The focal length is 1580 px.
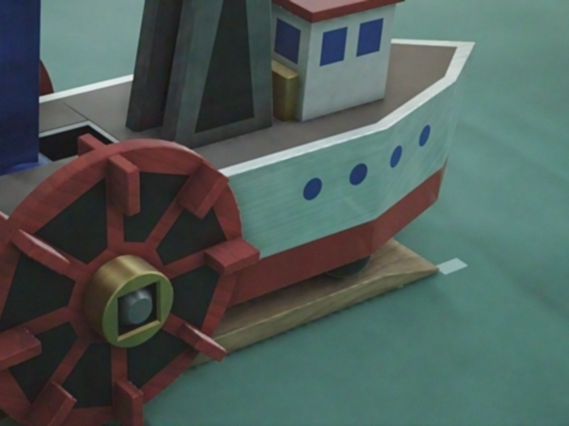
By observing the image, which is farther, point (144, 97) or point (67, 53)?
point (67, 53)

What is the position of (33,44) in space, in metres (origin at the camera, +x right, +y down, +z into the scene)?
(-0.054, -0.037, 0.344)

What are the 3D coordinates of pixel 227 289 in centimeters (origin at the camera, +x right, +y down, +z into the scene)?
(-1.3, 1.7, 35.8)

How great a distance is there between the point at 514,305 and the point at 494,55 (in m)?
0.171

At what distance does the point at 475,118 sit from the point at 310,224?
152mm

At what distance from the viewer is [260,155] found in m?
0.370

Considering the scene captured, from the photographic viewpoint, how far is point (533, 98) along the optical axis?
1.777 feet

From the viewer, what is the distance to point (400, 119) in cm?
39.5

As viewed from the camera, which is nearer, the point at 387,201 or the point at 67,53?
the point at 387,201

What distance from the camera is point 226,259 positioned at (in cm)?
34.6

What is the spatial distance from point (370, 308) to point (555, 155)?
0.118 meters

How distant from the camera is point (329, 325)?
0.405 metres

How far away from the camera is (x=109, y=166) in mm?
318

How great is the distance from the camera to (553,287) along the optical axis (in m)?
0.432

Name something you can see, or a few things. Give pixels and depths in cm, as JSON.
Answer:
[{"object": "wheel", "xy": [81, 359], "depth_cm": 33.7}]

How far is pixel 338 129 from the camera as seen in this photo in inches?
15.20

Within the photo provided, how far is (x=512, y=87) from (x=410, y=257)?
0.134 metres

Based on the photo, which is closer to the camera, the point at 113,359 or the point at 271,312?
the point at 113,359
